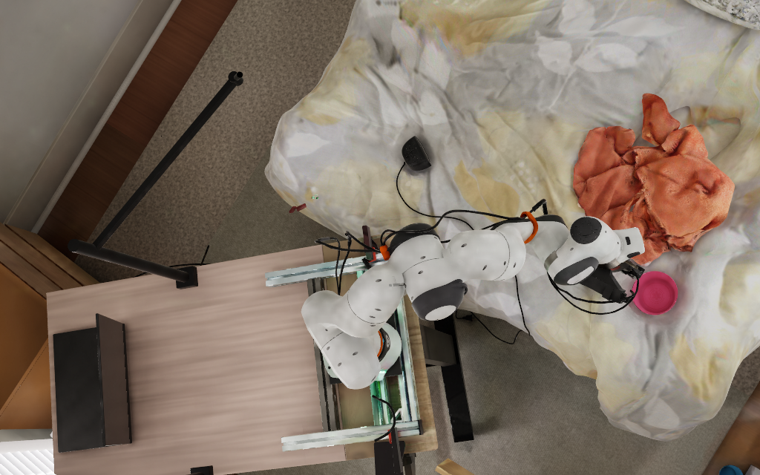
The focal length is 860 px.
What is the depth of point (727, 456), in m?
2.86
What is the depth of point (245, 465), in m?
2.45
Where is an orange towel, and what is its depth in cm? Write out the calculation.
Pixel: (610, 176)
Edge pixels: (609, 126), (692, 249)
Span in the image = √((692 − 609)² + (249 − 126)²) = 148 px
Physical span ≈ 41.7 cm
Depth = focal length × physical span / span in the image = 860 × 41.7 / 148 = 242.3 cm
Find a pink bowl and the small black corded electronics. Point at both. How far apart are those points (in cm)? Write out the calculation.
Pink bowl: at (654, 297), depth ≈ 233.0 cm
Small black corded electronics: at (412, 154), depth ≈ 253.9 cm
Difference in the image plane ≈ 77.1 cm
Depth difference = 253.9 − 233.0 = 20.9 cm
Total distance = √(difference in the image plane² + depth difference²) = √(77.1² + 20.9²) = 79.9 cm
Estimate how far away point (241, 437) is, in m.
2.46
